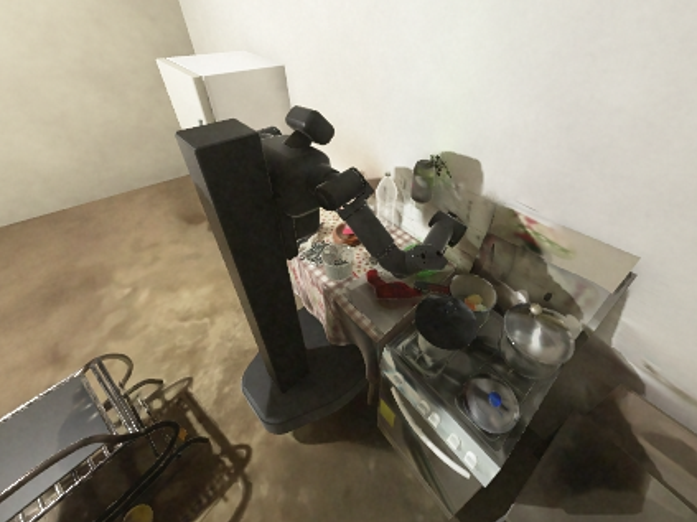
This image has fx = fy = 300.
Is the camera more than 2 feet away from the large pot at (506, 348)? True or false?

True.

From this vantage point, how far off is the hanging plant container at (425, 191)?

4.2 feet.

Depth order question: does the dark lid at (460, 330) come after the cooking vessel at (460, 287) going away from the camera? True or false?

False.

